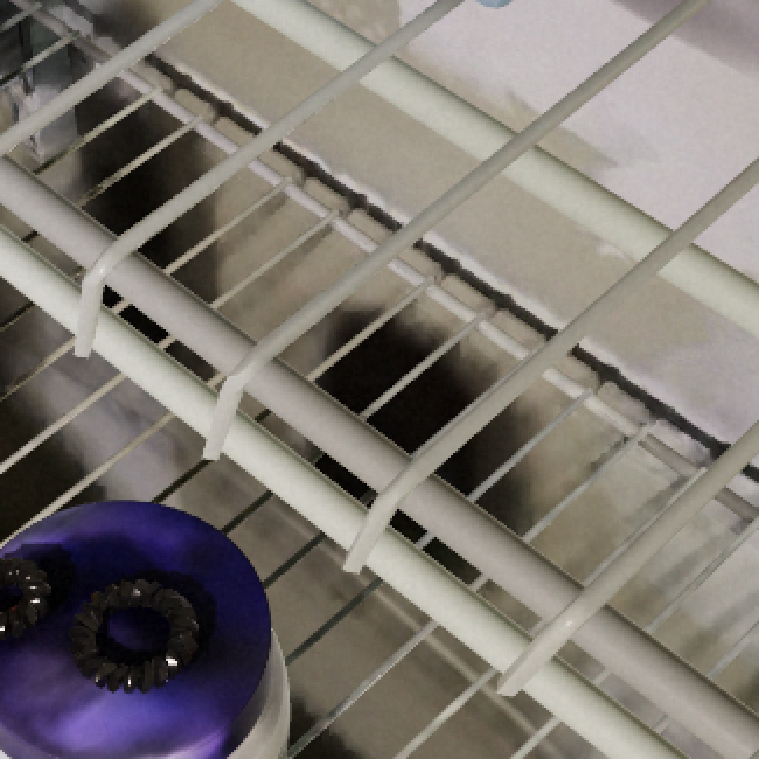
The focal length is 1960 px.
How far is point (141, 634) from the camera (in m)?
0.56
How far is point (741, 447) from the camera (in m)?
0.23
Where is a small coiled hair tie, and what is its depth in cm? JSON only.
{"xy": [1, 627], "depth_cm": 54.9}
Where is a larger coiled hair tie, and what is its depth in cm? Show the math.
Location: (150, 594)
Edges: (70, 636), (198, 636)
Apparent size = 198 - 70 = 128 px
Real size ≈ 3.6 cm
Distance from the camera = focal length · real size / apparent size = 1960 · 3.6 / 128 = 55.1 cm
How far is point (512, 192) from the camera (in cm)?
73.2
